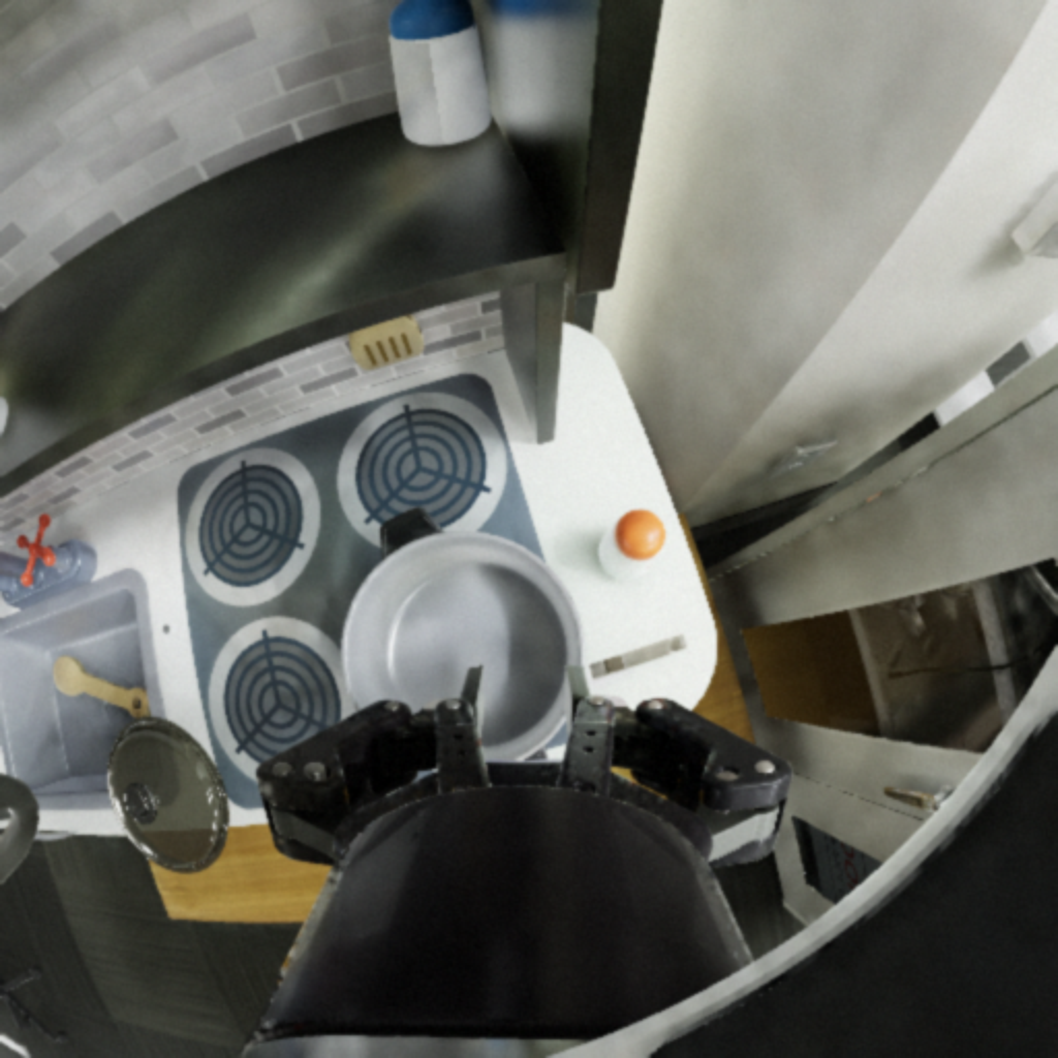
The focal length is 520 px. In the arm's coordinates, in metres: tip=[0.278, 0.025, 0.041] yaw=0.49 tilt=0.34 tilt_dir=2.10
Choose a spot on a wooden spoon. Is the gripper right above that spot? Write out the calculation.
Wooden spoon: pixel (102, 689)
Going straight down, the gripper lands at: (528, 681)
Error right in the image ≈ -0.400 m
Error up in the image ≈ -0.045 m
Image right, in the arm's axes = (cos(yaw), sin(yaw)) = (cos(0.49), sin(0.49)) = (0.882, 0.471)
Image up, in the arm's axes = (-sin(yaw), cos(yaw)) = (-0.471, 0.882)
Move = error right * image right + error up * image up = -0.400 * (0.882, 0.471) + (-0.045) * (-0.471, 0.882) = (-0.332, -0.228) m
Goal = tip + move = (0.278, 0.025) + (-0.332, -0.228) = (-0.054, -0.203) m
Length of the move = sqrt((-0.332)^2 + (-0.228)^2) = 0.403 m
Lined up (within 0.02 m)? 0.403 >= 0.02, so no
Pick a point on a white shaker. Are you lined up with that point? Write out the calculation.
White shaker: pixel (633, 546)
Going straight down, the gripper lands at: (528, 681)
Error right in the image ≈ 0.055 m
Error up in the image ≈ 0.071 m
Image right, in the arm's axes = (cos(yaw), sin(yaw)) = (cos(0.49), sin(0.49)) = (0.882, 0.471)
Image up, in the arm's axes = (-sin(yaw), cos(yaw)) = (-0.471, 0.882)
Move = error right * image right + error up * image up = 0.055 * (0.882, 0.471) + 0.071 * (-0.471, 0.882) = (0.015, 0.089) m
Goal = tip + move = (0.278, 0.025) + (0.015, 0.089) = (0.293, 0.114) m
Length of the move = sqrt(0.015^2 + 0.089^2) = 0.090 m
Lined up (within 0.02 m)? 0.090 >= 0.02, so no
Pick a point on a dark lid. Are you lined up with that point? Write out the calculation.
Dark lid: pixel (176, 833)
Going straight down, the gripper lands at: (528, 681)
Error right in the image ≈ -0.238 m
Error up in the image ≈ -0.125 m
Image right, in the arm's axes = (cos(yaw), sin(yaw)) = (cos(0.49), sin(0.49)) = (0.882, 0.471)
Image up, in the arm's axes = (-sin(yaw), cos(yaw)) = (-0.471, 0.882)
Move = error right * image right + error up * image up = -0.238 * (0.882, 0.471) + (-0.125) * (-0.471, 0.882) = (-0.151, -0.222) m
Goal = tip + move = (0.278, 0.025) + (-0.151, -0.222) = (0.127, -0.197) m
Length of the move = sqrt((-0.151)^2 + (-0.222)^2) = 0.268 m
Lined up (within 0.02 m)? 0.268 >= 0.02, so no
